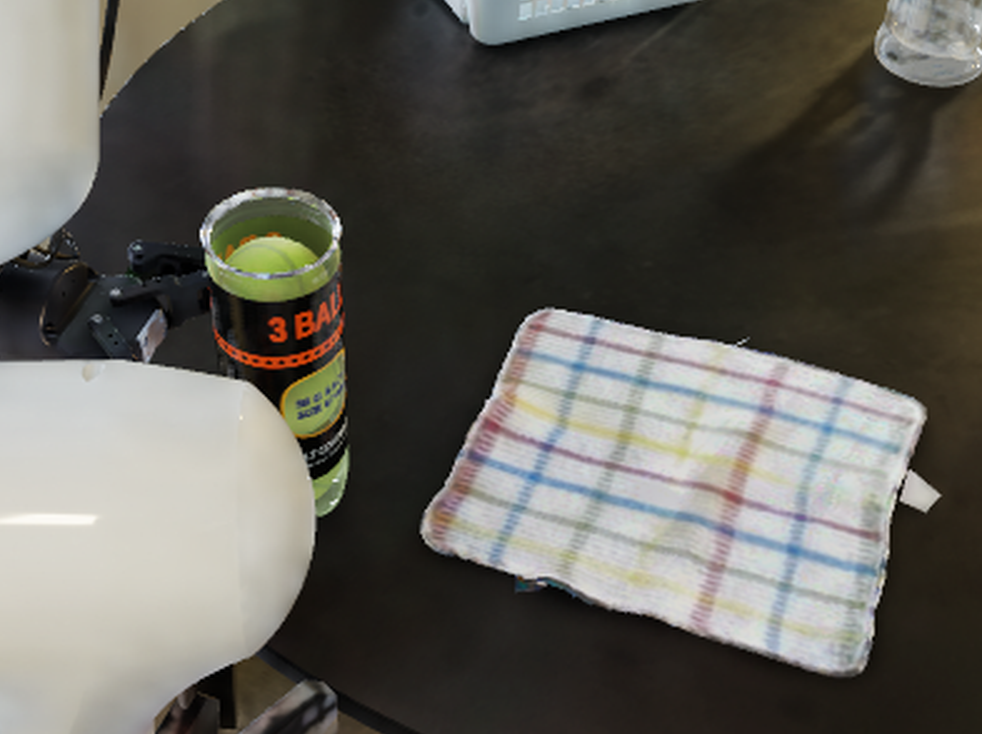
- the white checkered cloth physical width (m): 0.278
- real distance the white checkered cloth @ x=590, y=490 to the clear glass mug @ x=925, y=46 (m): 0.571
- depth of the white checkered cloth (m): 1.042
